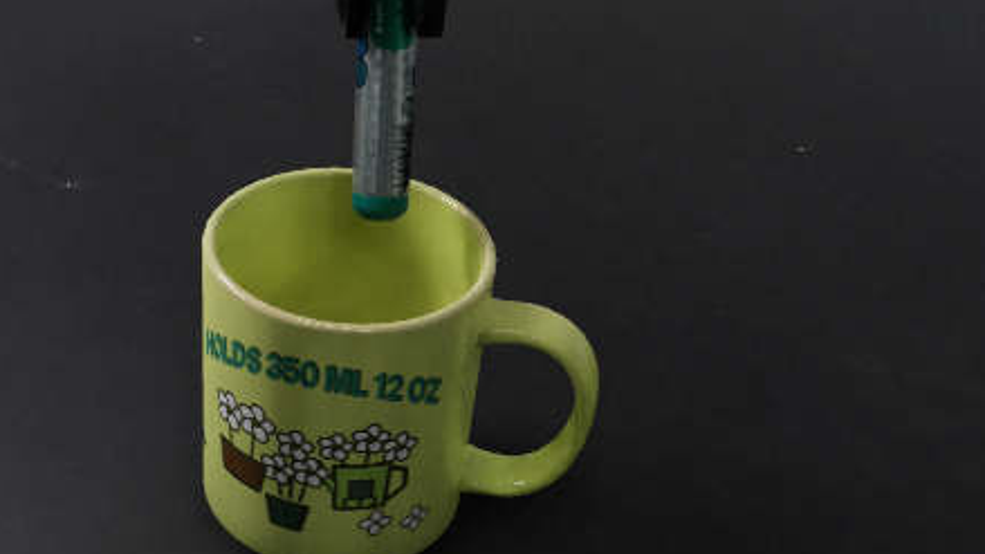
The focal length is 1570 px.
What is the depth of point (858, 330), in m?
0.609
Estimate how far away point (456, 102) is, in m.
0.741
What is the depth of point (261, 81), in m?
0.745
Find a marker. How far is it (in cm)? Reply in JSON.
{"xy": [384, 99], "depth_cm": 45.4}
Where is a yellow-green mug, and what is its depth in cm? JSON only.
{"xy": [360, 398], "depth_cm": 44.1}
